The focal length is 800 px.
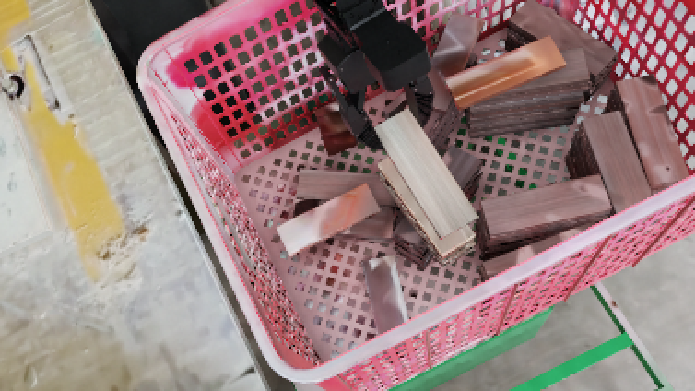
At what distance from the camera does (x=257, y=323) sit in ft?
2.527

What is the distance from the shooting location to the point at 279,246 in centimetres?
120.5

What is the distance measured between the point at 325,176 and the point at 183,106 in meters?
0.273

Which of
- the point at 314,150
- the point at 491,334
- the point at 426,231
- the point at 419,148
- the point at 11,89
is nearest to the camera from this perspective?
the point at 11,89

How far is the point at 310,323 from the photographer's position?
3.814ft

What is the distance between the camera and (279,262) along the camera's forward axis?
1.197 meters

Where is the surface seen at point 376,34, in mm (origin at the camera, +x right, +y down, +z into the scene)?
(25, -147, 736)

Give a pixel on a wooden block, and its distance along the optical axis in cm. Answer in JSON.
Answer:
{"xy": [544, 58], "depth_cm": 108.1}

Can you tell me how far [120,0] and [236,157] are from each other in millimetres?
419

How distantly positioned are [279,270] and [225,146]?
0.661ft

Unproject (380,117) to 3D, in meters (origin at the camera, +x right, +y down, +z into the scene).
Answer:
(0.049, -0.122, 1.256)

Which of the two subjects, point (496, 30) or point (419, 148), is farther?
point (496, 30)

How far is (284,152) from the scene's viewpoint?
1254mm

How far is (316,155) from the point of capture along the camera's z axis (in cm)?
124.7

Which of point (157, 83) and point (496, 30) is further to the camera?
point (496, 30)

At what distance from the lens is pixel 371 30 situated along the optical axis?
0.741 meters

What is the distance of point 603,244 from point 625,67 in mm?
406

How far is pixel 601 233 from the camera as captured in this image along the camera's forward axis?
76.6 cm
